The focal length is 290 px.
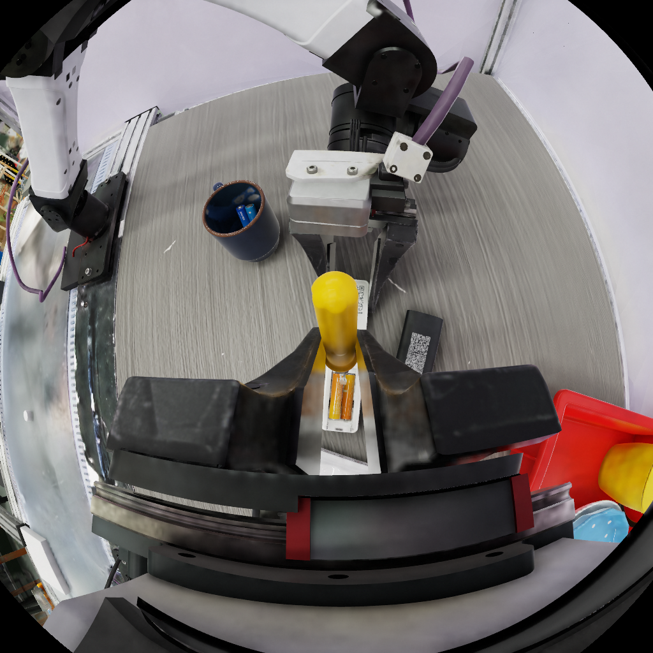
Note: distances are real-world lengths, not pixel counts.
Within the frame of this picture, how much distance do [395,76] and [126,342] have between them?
0.405 metres

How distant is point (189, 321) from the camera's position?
12.25 inches

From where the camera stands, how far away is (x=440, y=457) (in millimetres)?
31

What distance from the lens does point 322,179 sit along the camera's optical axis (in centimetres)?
12.6

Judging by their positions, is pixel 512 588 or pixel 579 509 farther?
pixel 579 509

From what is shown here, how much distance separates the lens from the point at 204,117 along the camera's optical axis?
14.80 inches

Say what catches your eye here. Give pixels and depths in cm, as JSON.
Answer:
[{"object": "yellow mug", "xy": [618, 455], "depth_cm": 20.2}, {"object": "dark blue mug", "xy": [220, 210], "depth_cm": 26.8}, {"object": "yellow screwdriver", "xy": [338, 327], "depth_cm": 10.3}]

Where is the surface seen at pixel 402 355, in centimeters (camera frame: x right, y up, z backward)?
(7.4, -2.8, -27.0)

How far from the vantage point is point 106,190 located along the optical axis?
0.347 metres

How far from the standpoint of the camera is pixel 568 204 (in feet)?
0.961

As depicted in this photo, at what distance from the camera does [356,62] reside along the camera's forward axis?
121mm

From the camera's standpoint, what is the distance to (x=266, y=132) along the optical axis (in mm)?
352

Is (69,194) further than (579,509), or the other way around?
(69,194)

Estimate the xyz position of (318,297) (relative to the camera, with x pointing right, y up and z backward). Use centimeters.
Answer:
(-0.3, 0.9, -9.3)

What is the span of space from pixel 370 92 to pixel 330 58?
0.036m

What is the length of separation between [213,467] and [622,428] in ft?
1.474

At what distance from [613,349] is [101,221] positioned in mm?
768

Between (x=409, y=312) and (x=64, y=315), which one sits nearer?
(x=409, y=312)
